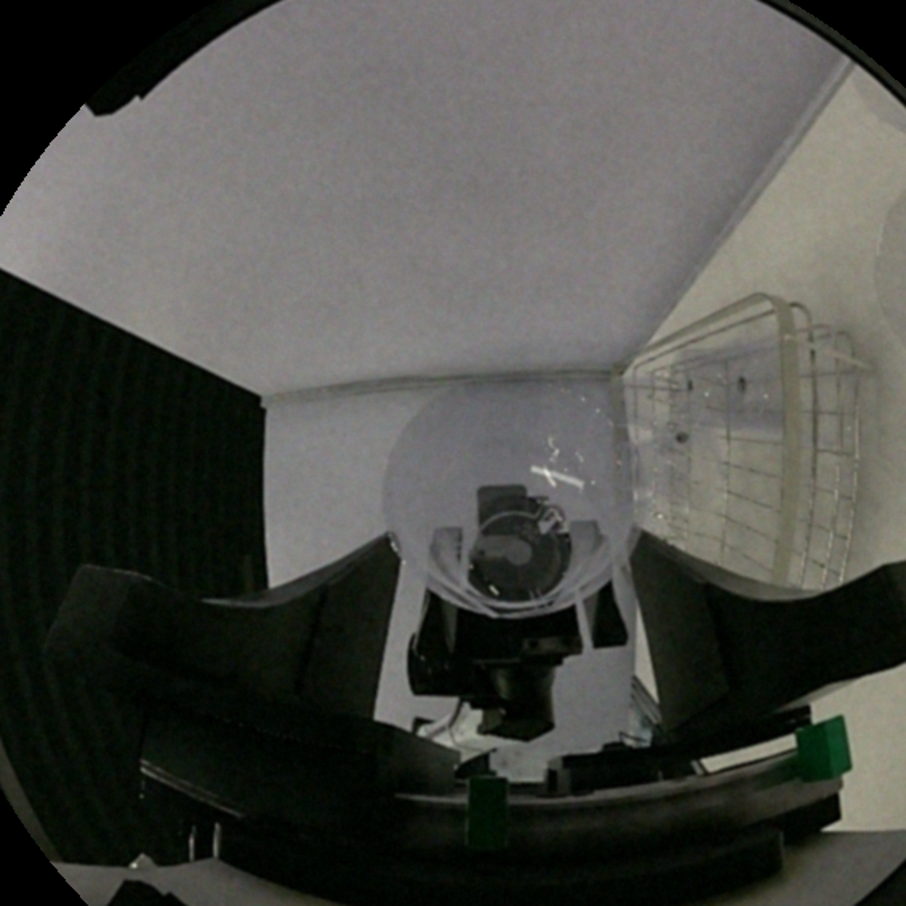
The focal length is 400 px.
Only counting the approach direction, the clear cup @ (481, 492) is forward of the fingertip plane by 0.041m.
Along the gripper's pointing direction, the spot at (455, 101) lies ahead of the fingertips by 0.311m.
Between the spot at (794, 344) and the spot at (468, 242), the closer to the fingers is the spot at (794, 344).
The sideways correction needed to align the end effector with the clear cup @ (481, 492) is 0.013m left.
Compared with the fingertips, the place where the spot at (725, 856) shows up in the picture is lower.
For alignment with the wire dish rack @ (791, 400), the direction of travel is right.
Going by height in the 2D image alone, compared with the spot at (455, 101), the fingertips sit lower.
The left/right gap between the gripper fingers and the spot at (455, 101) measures 0.043m left.
